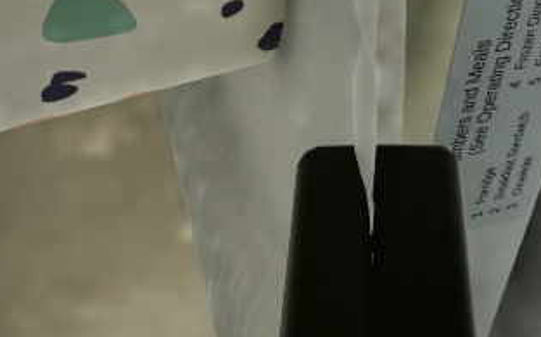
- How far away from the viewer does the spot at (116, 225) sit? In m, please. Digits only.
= 0.324
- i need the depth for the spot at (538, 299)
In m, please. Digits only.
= 0.273
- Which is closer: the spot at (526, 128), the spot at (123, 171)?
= spot at (526, 128)
